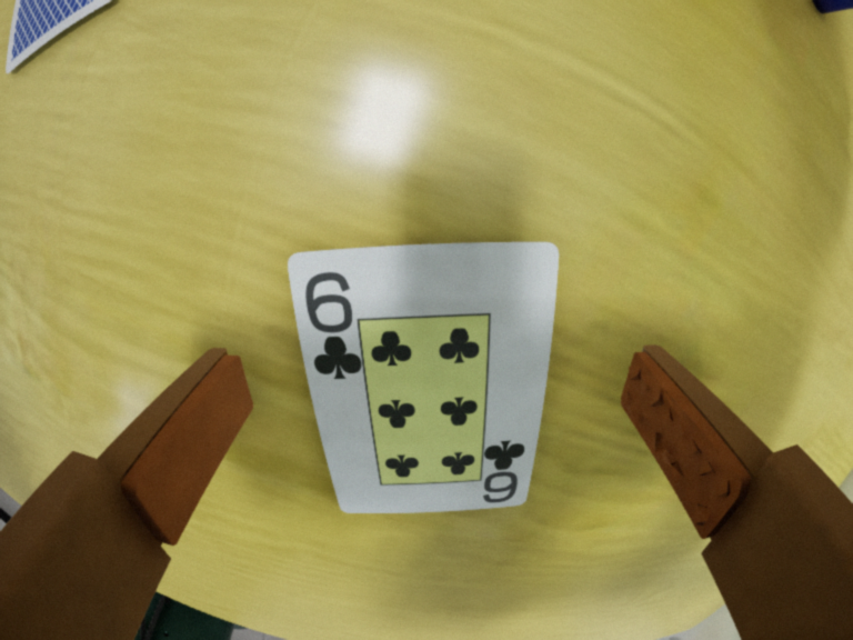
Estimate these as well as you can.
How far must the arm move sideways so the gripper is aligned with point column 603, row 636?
Probably 5.2 inches right.
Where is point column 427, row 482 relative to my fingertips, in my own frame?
Travel 0.1 inches left, 2.0 inches down and 0.9 inches forward.
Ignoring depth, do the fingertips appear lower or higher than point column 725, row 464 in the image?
In the image, the fingertips appear higher than point column 725, row 464.
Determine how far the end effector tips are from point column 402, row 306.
Distance is 1.0 inches.
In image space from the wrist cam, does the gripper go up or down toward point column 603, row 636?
Down, as the camera sees it.
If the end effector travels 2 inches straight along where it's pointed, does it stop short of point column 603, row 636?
No.
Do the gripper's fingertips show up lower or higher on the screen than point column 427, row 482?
The gripper's fingertips are higher in the 2D image.
